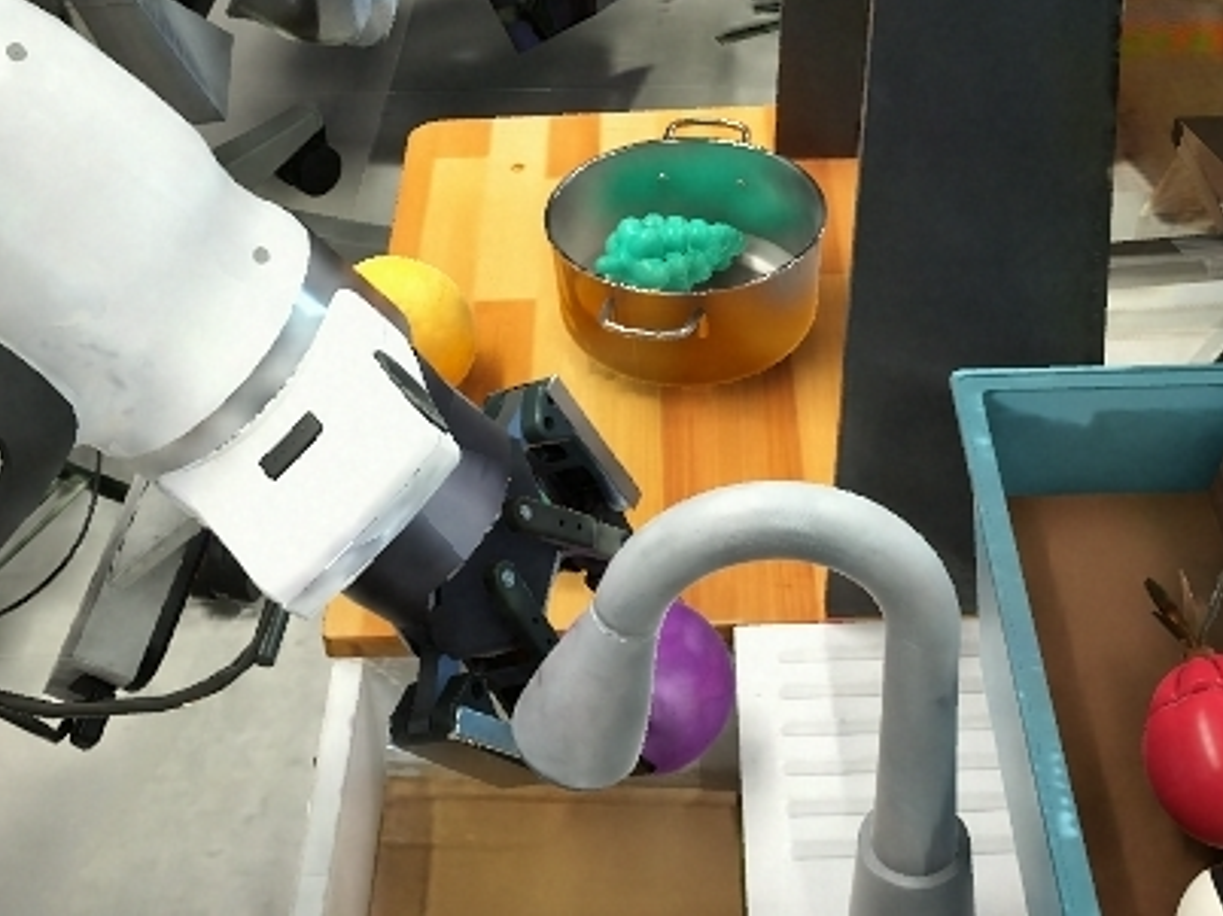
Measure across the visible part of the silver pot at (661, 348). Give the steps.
Real size: about 12.0 cm
Edges: (554, 252), (821, 252)
Size in the image = 821 - 554 = 267 px
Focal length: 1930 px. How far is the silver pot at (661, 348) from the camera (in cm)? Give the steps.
Depth = focal length * real size / size in the image = 1930 * 12.0 / 267 = 86.7 cm
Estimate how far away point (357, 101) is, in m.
2.261
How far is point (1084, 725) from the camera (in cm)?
54.6
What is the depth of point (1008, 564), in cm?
54.0
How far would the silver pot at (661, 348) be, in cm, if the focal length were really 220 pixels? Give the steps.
Depth = focal length * real size / size in the image = 220 * 12.0 / 267 = 9.9 cm
